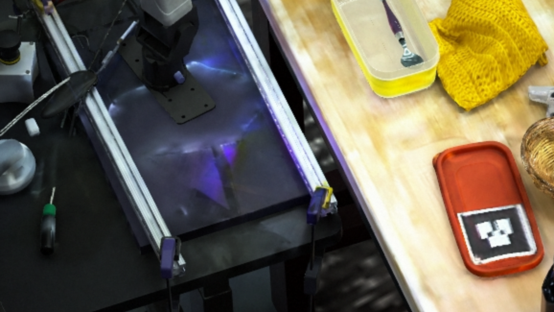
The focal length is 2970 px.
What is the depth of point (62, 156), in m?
4.503
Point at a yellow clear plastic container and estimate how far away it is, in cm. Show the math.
Position in the image: (360, 4)
Edges: (348, 44), (419, 8)
Apparent size = sqrt((419 - 348)^2 + (44 - 8)^2) = 80 px
Real size: about 12.0 cm
Distance from the camera = focal length * real size / apparent size = 2970 * 12.0 / 80 = 445.5 cm
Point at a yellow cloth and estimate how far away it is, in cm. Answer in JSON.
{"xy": [469, 69], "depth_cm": 442.6}
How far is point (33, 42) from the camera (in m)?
4.563
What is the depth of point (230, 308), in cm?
484.6
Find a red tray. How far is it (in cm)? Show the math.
Position in the image: (482, 236)
Edges: (449, 222), (528, 196)
Apparent size = sqrt((528 - 449)^2 + (222 - 196)^2) = 83 px
Real size: about 12.3 cm
Distance from the camera = focal length * real size / apparent size = 2970 * 12.3 / 83 = 440.1 cm
